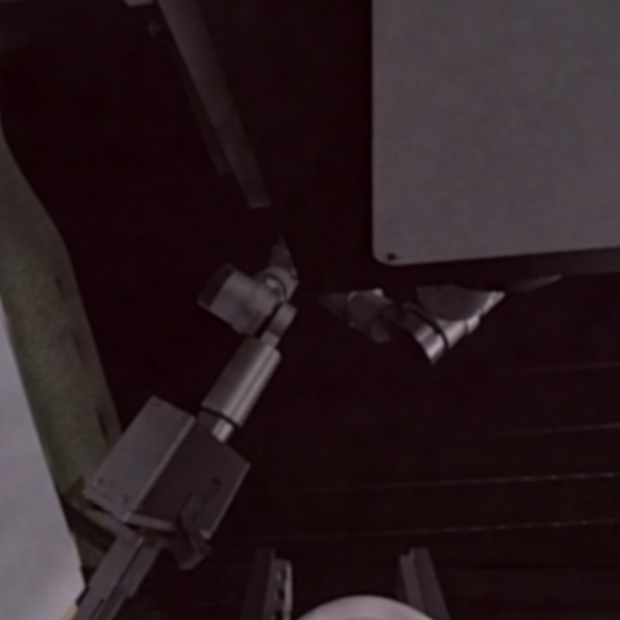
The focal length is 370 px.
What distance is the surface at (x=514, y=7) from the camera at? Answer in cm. about 8.6 centimeters
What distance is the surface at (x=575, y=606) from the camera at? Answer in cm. about 106.2 centimeters
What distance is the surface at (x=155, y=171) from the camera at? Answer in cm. about 95.0 centimeters
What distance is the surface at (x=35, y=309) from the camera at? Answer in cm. about 126.0 centimeters
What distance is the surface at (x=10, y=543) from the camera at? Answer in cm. about 44.6 centimeters
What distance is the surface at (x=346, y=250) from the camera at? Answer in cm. about 19.0 centimeters
